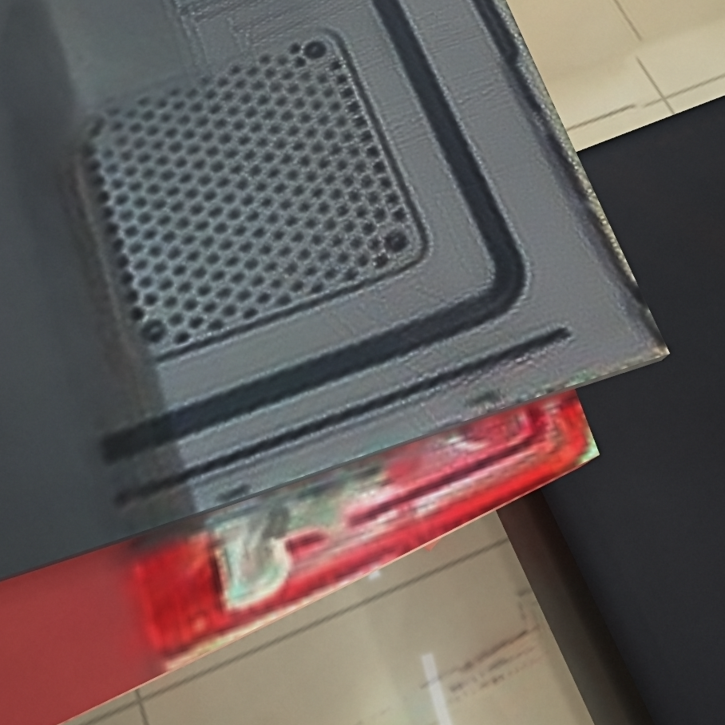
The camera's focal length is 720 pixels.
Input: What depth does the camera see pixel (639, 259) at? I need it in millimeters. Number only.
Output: 536
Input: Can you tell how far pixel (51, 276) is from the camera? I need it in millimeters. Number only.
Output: 304
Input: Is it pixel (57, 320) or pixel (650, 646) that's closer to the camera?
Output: pixel (57, 320)
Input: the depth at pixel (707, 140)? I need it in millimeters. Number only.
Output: 565
